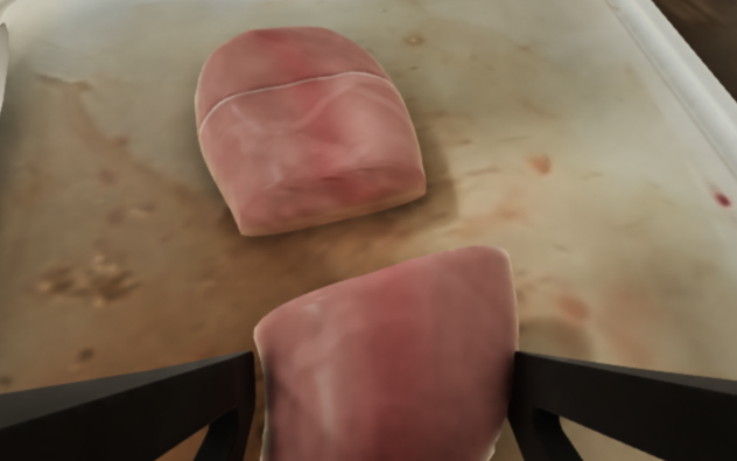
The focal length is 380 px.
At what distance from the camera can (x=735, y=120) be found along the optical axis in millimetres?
186

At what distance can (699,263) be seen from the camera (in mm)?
149

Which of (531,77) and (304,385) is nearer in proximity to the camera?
(304,385)

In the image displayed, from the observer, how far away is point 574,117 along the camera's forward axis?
18.6 cm

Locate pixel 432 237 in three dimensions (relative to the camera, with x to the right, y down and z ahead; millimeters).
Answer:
(24, 3, 151)

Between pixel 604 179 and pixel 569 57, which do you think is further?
pixel 569 57

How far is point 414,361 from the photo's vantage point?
76 mm

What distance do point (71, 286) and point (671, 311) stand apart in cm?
21.5

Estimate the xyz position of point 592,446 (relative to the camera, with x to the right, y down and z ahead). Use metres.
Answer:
(0.066, 0.064, 0.117)

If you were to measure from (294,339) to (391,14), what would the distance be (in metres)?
0.208

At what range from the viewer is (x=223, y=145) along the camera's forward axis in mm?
140

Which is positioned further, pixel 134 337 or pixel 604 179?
pixel 604 179

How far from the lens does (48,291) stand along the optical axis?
0.136 meters

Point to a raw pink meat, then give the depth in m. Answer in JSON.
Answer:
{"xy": [420, 428], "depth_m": 0.072}

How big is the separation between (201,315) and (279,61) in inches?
4.06

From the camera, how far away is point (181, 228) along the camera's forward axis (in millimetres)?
151

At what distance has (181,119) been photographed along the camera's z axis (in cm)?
18.1

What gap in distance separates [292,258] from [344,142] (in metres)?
0.047
